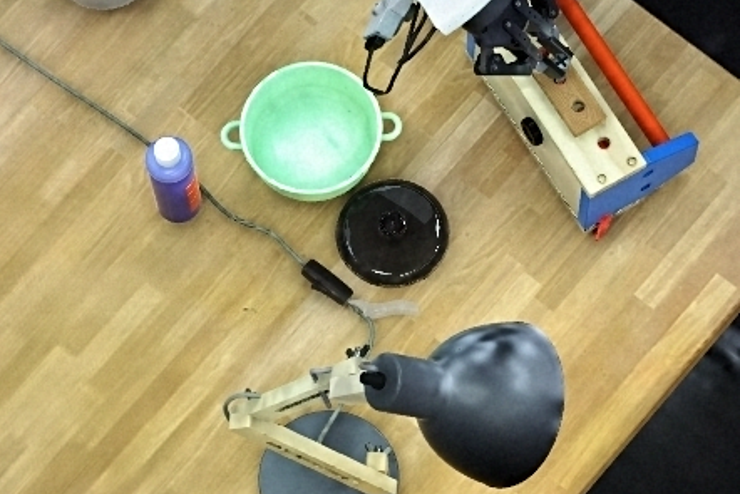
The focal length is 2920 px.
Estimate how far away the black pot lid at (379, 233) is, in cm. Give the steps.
Physical size ~ 12.5 cm
Opposite edges: (334, 233), (450, 233)
Apparent size = 450 - 334 = 116 px
Depth = focal length * physical size / apparent size = 2920 * 12.5 / 116 = 314.7 cm
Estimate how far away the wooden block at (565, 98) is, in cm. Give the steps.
Physical size ~ 4.2 cm
Opposite edges: (553, 107), (585, 85)
Apparent size = sqrt((585 - 553)**2 + (107 - 85)**2) = 39 px
Depth = focal length * physical size / apparent size = 2920 * 4.2 / 39 = 314.5 cm
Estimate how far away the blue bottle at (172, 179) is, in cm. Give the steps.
Physical size ~ 4.8 cm
Opposite edges: (150, 184), (195, 174)
Apparent size = sqrt((195 - 150)**2 + (184 - 174)**2) = 46 px
Depth = focal length * physical size / apparent size = 2920 * 4.8 / 46 = 304.7 cm
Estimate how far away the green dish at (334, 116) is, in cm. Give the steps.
Physical size ~ 15.7 cm
Opposite edges: (260, 82), (363, 176)
Apparent size = sqrt((363 - 260)**2 + (176 - 82)**2) = 139 px
Depth = focal length * physical size / apparent size = 2920 * 15.7 / 139 = 329.8 cm
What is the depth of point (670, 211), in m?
3.169
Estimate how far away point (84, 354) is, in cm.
314.3
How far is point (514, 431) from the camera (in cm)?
262.6
